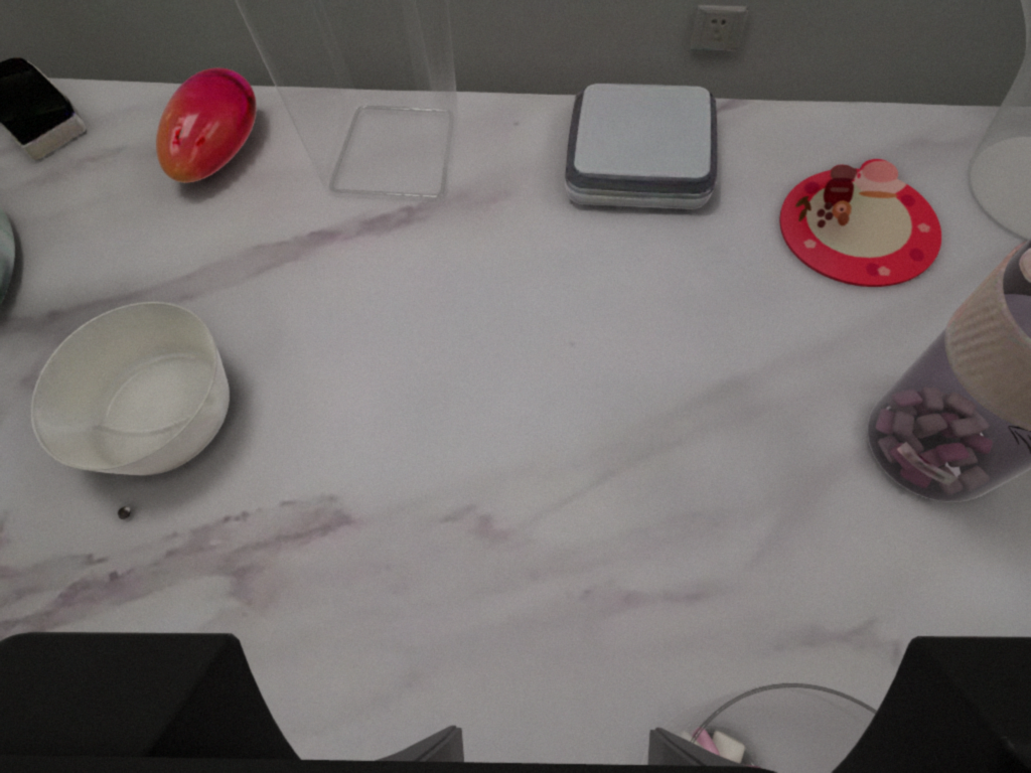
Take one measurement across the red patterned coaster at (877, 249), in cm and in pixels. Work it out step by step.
Real size ≈ 11.2 cm
Edges: (812, 176), (909, 279)
Apparent size = √((909 − 812)² + (279 − 176)²) = 141 px
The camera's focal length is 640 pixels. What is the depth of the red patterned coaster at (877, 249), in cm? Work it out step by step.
Distance from the camera = focal length × real size / apparent size = 640 × 11.2 / 141 = 50.8 cm
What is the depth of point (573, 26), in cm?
125.9
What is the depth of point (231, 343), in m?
0.468
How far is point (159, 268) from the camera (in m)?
0.507
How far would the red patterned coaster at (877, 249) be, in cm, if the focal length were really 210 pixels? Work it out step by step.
Distance from the camera = focal length × real size / apparent size = 210 × 11.2 / 141 = 16.7 cm
